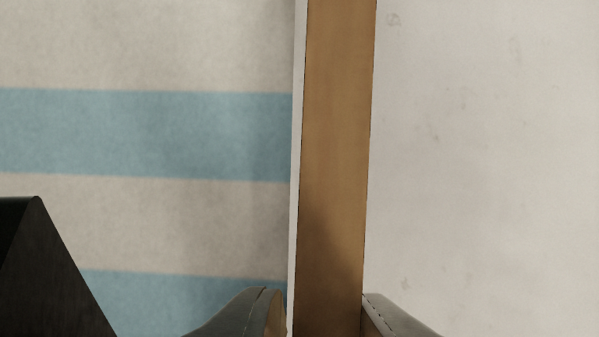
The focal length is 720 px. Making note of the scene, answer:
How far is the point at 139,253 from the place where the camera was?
0.158 m

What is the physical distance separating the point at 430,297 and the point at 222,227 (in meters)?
0.128

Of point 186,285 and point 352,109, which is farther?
point 186,285

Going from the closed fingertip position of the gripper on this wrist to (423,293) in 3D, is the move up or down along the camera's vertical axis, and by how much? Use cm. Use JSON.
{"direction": "down", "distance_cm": 2.4}

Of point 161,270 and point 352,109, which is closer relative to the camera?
point 352,109

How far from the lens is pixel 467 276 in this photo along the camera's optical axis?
0.852 ft

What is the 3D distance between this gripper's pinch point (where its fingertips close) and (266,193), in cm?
2.8

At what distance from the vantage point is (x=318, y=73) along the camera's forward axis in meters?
0.121

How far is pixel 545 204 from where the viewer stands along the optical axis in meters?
0.259

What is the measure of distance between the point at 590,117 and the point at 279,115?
0.153 m

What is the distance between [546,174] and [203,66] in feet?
0.503

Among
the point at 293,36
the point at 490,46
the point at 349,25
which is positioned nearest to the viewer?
the point at 349,25

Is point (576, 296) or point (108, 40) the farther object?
point (576, 296)

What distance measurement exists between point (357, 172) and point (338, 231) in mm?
10

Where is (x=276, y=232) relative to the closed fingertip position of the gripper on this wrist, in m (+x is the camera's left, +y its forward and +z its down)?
(0.009, 0.020, -0.007)

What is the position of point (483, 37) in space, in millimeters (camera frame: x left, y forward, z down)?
(-66, 259, -47)

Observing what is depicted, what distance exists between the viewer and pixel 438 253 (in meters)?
0.260

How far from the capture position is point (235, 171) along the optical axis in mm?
154

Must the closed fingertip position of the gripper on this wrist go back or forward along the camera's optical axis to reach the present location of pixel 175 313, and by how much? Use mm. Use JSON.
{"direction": "forward", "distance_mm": 24}

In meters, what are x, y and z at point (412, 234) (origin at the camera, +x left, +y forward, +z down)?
(-0.041, 0.259, 0.024)

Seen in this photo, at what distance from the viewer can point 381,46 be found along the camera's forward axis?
259 millimetres

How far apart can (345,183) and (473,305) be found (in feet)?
0.513

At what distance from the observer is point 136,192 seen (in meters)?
0.158

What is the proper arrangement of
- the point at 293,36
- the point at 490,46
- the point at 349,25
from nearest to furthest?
the point at 349,25 → the point at 293,36 → the point at 490,46

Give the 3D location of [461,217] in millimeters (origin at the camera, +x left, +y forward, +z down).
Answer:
(-58, 259, 18)

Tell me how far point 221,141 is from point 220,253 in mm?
24

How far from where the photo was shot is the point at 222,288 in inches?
6.10
